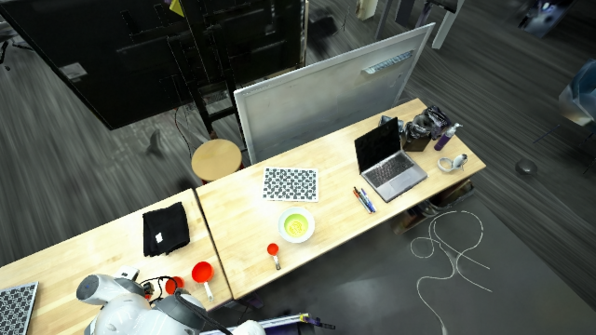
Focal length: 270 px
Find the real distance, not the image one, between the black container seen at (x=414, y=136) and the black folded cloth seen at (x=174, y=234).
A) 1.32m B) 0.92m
A)
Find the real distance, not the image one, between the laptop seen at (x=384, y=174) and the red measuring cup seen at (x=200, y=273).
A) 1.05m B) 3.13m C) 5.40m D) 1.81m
A)
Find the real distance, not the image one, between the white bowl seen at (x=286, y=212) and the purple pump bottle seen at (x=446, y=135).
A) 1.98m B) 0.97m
B)
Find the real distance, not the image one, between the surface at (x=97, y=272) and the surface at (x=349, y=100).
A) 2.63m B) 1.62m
B)
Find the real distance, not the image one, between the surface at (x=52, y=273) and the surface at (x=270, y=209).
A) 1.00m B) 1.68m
A)
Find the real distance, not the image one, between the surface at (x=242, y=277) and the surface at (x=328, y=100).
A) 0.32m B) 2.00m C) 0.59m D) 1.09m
D)
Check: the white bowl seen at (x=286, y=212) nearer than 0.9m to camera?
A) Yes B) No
B)
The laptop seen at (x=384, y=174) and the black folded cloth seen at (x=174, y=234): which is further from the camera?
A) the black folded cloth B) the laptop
B)
